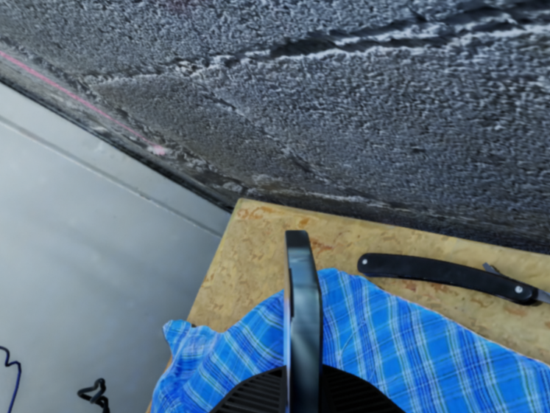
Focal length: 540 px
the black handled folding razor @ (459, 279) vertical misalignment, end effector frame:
2 cm down
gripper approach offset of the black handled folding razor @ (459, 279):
20 cm
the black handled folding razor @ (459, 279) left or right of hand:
Right
